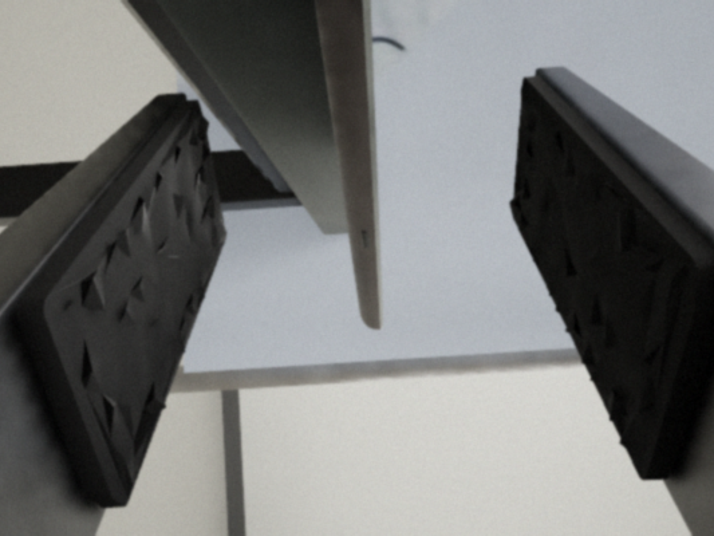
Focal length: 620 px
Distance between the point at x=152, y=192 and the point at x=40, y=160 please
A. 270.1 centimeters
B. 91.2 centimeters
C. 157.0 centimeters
C

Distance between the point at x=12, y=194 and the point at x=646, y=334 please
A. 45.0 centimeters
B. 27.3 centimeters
A

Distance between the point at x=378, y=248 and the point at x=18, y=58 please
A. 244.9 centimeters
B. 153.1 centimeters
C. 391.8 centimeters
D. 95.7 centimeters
B

